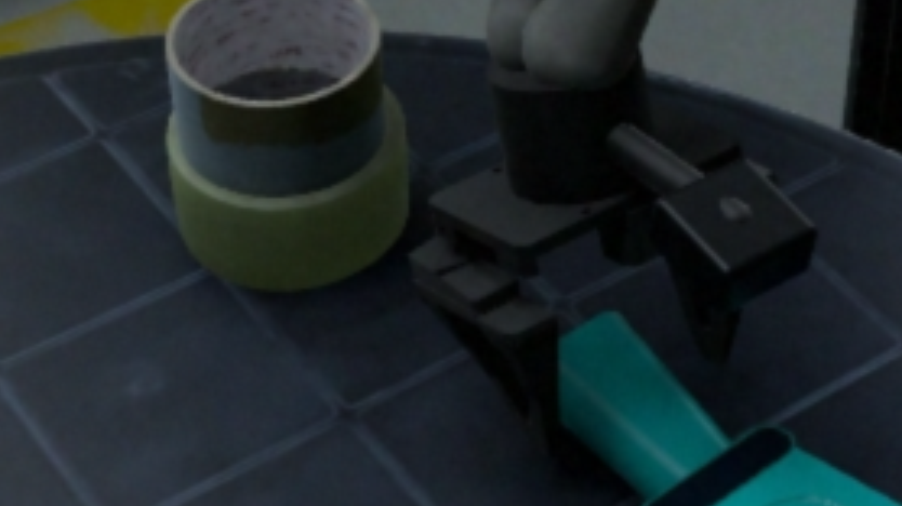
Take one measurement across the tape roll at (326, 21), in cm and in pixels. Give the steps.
True size ≈ 8.3 cm
Edges: (172, 95), (382, 74)
Size in the image = √((382 - 172)² + (95 - 74)²) = 211 px
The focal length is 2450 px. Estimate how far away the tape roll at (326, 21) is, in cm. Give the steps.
Distance from the camera = focal length × true size / size in the image = 2450 × 8.3 / 211 = 96.4 cm
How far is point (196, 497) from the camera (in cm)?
93.2
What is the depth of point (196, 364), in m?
0.98
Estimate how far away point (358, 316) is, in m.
1.00
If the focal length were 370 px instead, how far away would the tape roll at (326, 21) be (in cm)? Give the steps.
Distance from the camera = focal length × true size / size in the image = 370 × 8.3 / 211 = 14.6 cm
